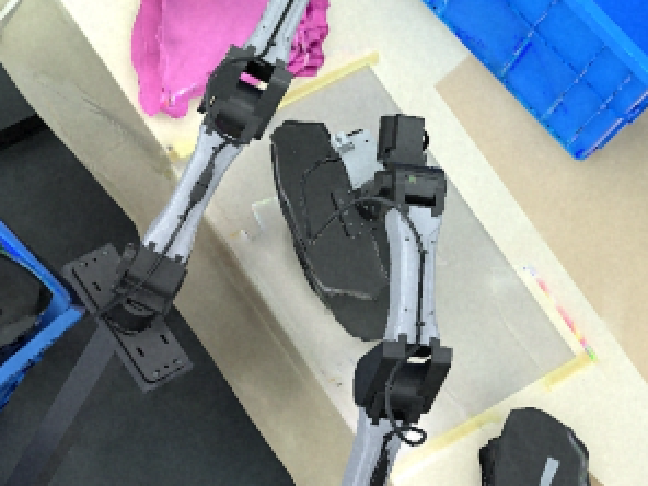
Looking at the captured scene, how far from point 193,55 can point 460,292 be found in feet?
1.669

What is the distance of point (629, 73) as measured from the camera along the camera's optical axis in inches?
169.57

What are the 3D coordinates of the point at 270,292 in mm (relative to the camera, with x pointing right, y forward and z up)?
(-75, 4275, -69)

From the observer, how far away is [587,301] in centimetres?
442.7

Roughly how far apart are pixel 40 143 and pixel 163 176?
81.2 centimetres

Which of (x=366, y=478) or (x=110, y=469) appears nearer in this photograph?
(x=366, y=478)

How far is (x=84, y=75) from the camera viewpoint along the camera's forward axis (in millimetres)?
4406

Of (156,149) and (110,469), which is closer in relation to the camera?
(156,149)

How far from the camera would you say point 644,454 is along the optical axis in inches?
171.05

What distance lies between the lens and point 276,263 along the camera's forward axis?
429.8 centimetres

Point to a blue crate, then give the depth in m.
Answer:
(561, 5), 4.327 m

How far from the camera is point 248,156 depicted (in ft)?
14.302

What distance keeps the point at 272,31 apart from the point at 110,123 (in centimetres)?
53.2

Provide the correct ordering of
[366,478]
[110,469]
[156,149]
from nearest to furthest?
[366,478] → [156,149] → [110,469]

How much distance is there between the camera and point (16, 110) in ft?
16.848

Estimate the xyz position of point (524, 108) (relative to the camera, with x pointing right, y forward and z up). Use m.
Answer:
(0.296, 4.538, 0.199)

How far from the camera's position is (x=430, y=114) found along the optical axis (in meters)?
4.484

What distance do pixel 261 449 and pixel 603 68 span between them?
3.305ft
